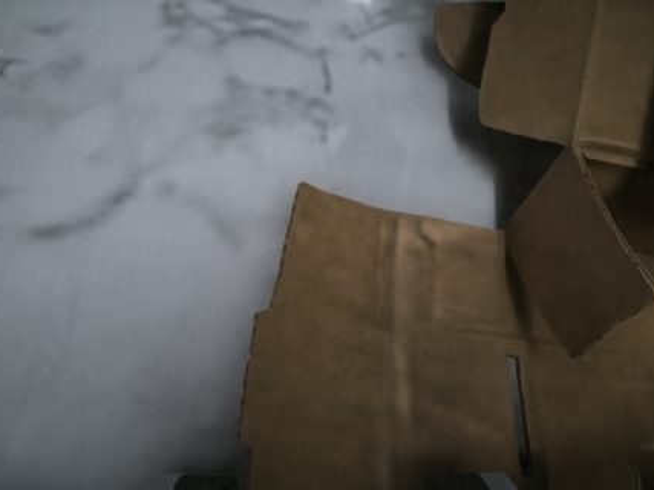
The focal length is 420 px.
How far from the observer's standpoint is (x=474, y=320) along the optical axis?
11.0 centimetres

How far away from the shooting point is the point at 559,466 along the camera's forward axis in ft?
0.281

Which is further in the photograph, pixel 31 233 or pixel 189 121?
pixel 189 121

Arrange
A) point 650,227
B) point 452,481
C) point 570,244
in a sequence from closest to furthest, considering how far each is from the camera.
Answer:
point 452,481 → point 570,244 → point 650,227

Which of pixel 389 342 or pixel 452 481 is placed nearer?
pixel 452 481

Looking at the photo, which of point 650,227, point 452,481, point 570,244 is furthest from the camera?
point 650,227

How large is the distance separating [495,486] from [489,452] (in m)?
0.025

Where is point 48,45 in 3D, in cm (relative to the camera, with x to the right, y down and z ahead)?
(-8.6, -6.1, 13.1)

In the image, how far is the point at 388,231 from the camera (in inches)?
4.58

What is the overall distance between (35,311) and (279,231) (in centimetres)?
6.0

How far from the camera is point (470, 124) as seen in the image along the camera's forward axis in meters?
0.144

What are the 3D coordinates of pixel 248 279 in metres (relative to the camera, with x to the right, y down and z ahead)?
(-0.020, 0.009, 0.108)

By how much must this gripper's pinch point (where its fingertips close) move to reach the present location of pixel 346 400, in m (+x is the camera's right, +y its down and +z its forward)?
(0.004, -0.015, 0.014)

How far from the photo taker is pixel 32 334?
95 millimetres

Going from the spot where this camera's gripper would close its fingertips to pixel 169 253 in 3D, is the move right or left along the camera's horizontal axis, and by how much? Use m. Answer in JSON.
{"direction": "left", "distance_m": 0.041}

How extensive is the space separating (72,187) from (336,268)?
0.073 metres

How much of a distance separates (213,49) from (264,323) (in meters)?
0.098

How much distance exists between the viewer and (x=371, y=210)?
116 millimetres

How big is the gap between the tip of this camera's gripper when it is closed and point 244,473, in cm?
2.0

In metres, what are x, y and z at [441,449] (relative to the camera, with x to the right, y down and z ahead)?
(0.026, 0.046, 0.094)

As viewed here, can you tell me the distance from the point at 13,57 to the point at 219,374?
0.373 feet

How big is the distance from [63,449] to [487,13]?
16.9cm

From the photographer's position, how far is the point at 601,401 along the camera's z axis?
106 millimetres

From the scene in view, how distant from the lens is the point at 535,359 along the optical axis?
0.108 metres

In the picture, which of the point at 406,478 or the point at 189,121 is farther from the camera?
the point at 189,121

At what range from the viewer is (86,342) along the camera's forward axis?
0.315 feet
